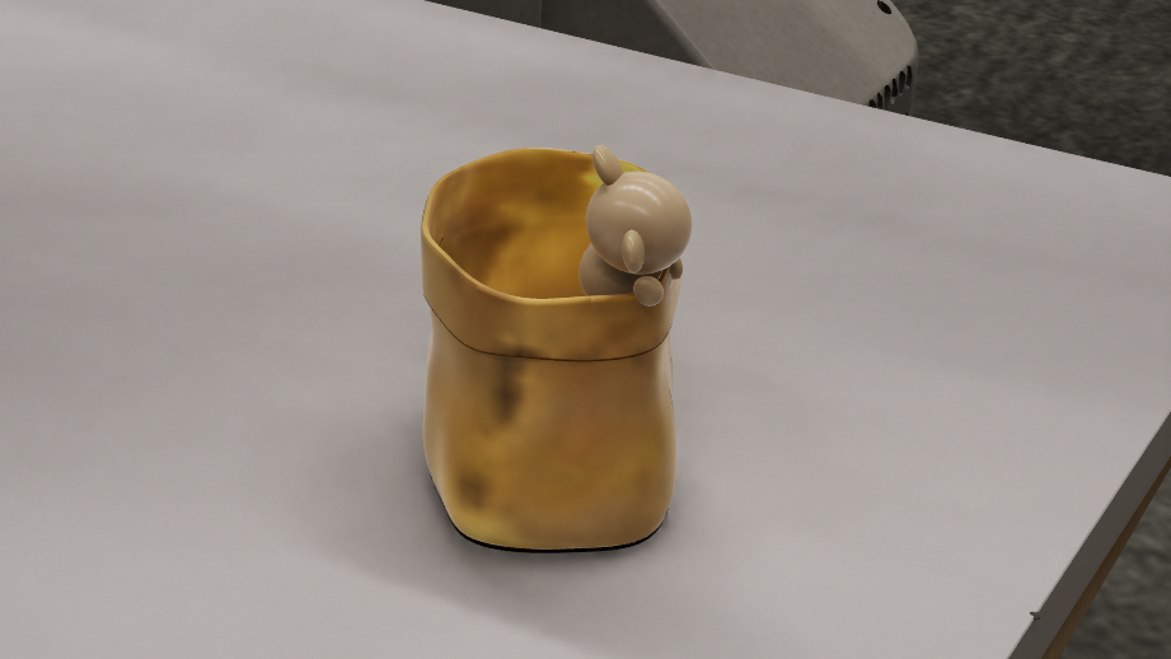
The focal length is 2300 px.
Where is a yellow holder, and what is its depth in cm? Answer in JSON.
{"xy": [540, 448], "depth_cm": 57.6}
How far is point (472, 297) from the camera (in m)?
0.564
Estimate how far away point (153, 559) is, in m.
0.592
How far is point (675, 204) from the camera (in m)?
0.552
